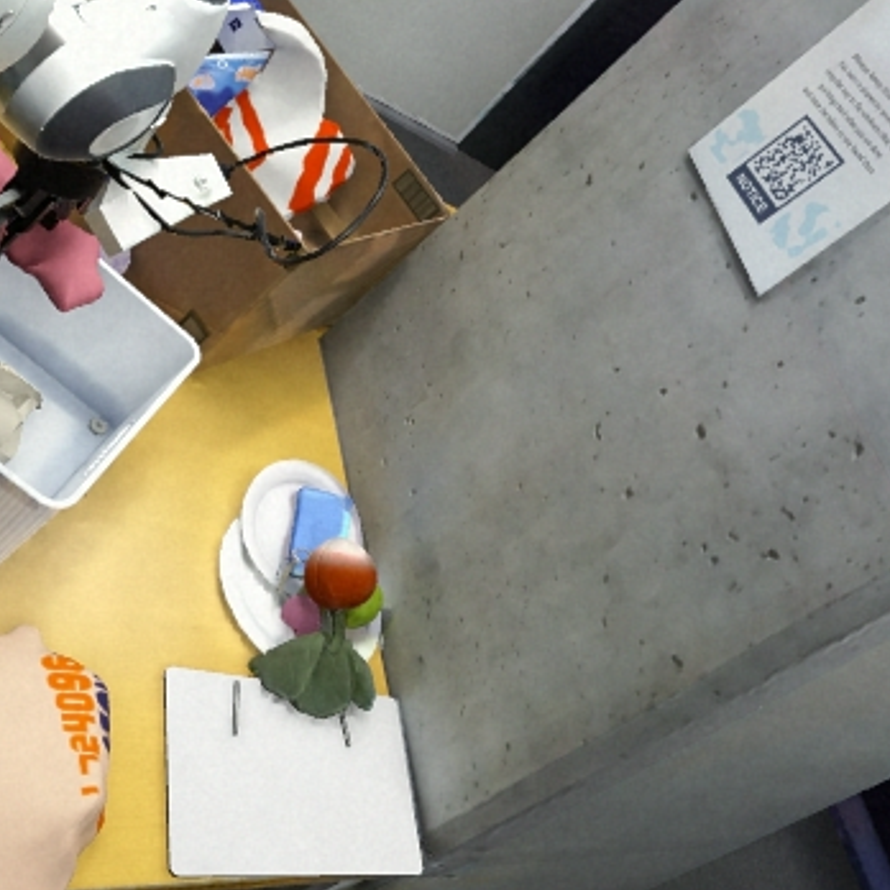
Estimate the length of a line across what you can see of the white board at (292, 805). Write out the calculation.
Actual size ≈ 17.4 cm
Edges: (292, 706), (292, 877)
Size in pixels = 877 - 706 = 171 px
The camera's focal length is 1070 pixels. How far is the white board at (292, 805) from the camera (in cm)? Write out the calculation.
Distance = focal length · actual size / size in pixels = 1070 · 17.4 / 171 = 108.9 cm
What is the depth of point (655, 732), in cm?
105.0
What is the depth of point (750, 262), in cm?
110.4
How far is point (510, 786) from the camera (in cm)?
112.9
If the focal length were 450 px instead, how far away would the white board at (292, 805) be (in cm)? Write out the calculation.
Distance = focal length · actual size / size in pixels = 450 · 17.4 / 171 = 45.8 cm
